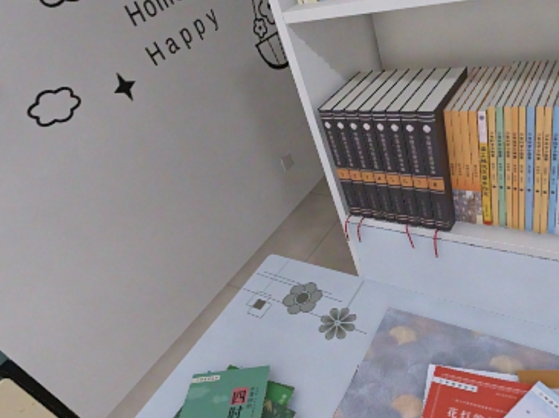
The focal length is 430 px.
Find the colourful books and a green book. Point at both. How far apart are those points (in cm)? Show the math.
Colourful books: at (518, 147), depth ≈ 64.5 cm
Green book: at (235, 406), depth ≈ 79.4 cm
Difference across the image ≈ 65.6 cm
Depth difference = 79.4 − 64.5 = 14.9 cm
Distance = √(difference across the image² + depth difference²) = √(65.6² + 14.9²) = 67.3 cm
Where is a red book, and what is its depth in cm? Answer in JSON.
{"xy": [466, 412], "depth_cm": 68.6}
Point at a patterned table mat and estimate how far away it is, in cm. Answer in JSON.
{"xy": [405, 351], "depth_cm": 81.9}
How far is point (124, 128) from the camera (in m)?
1.68
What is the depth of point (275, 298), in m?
1.02
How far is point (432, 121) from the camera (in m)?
0.65
